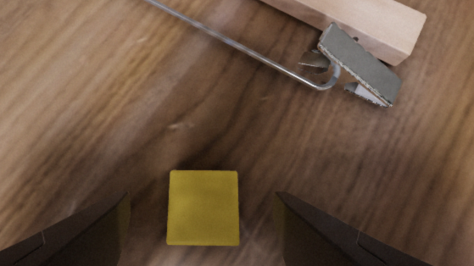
1. How far do you have to raise or lower the gripper, in its own frame, to point straight at the wooden bar at column 353, row 54? Report lengths in cm. Round it. Digits only. Count down as positive.
-5
2. Checking alignment with the wooden bar at column 353, row 54: does the arm go left or right?
right
3. what's the in-plane offset to the spot at column 155, row 85 from the tool tip's line
Report lengths in cm. Round it. Digits only. Use signs: + is right and down.
[-2, -4]
